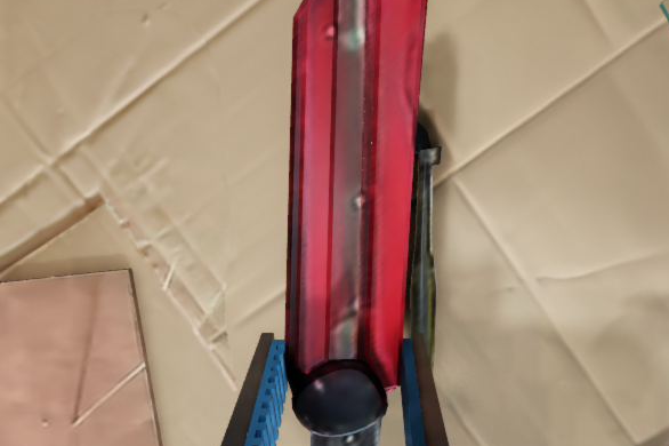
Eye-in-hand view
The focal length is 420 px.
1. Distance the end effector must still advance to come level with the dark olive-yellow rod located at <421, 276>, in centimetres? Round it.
Approximately 7 cm.
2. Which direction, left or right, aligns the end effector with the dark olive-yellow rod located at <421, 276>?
Right.
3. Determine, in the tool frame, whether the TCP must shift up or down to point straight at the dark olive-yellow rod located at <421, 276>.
Down.
